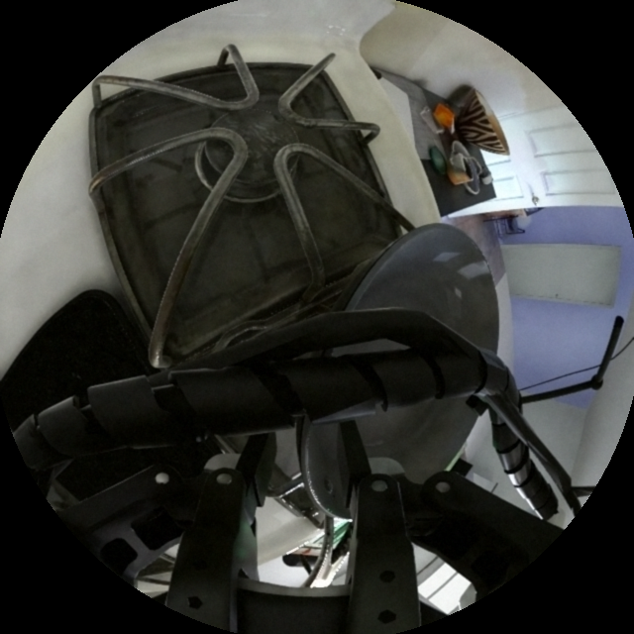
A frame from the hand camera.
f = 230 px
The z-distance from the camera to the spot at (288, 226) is 164 millimetres.
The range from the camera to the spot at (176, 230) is 126 millimetres.
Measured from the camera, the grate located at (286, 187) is 104 millimetres away.
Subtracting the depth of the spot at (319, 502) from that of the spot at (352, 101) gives 74 millimetres.
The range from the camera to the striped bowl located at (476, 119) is 429 millimetres.
